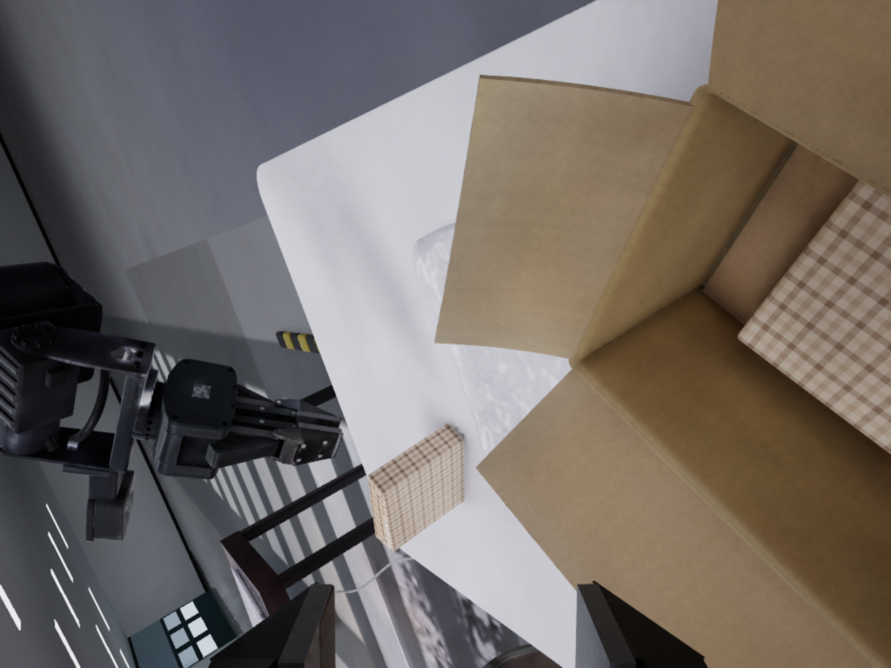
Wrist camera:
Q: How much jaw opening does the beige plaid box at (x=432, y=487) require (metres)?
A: about 0.114m
